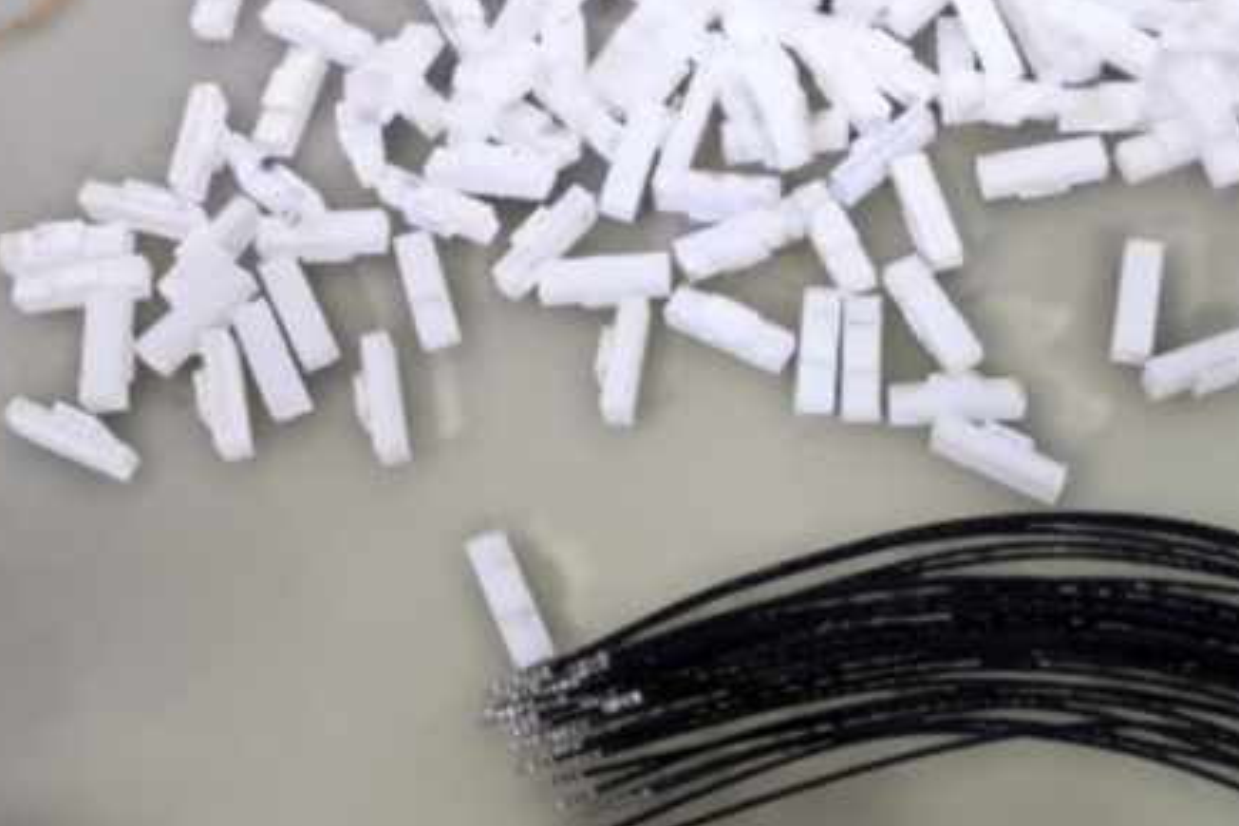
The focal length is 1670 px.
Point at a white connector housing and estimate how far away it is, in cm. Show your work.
Location: (514, 593)
Edges: (482, 535), (536, 660)
Apparent size = √((536 - 482)² + (660 - 535)²) = 136 px
Physical size ≈ 2.9 cm
Distance = focal length × physical size / apparent size = 1670 × 2.9 / 136 = 35.6 cm
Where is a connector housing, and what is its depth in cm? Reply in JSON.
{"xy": [269, 368], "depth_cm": 35.4}
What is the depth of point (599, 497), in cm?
34.7
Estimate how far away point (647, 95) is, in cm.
38.3
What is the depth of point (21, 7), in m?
0.413
